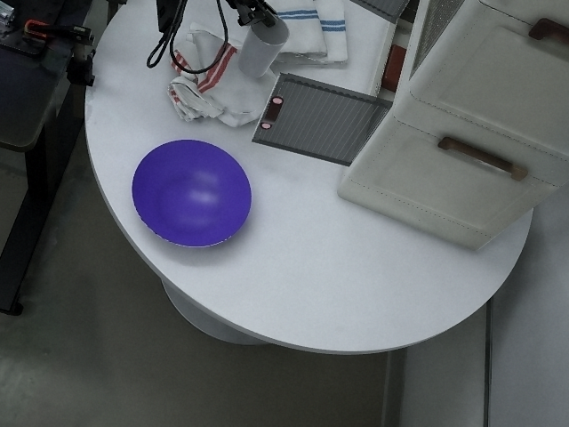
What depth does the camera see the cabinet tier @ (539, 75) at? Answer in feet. ~3.1 ft.
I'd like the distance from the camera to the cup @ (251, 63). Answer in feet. ~3.9 ft.
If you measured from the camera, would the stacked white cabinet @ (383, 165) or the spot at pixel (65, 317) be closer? The stacked white cabinet @ (383, 165).
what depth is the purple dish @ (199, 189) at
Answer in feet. ~4.1 ft.
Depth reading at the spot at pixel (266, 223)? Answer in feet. ~4.1 ft.
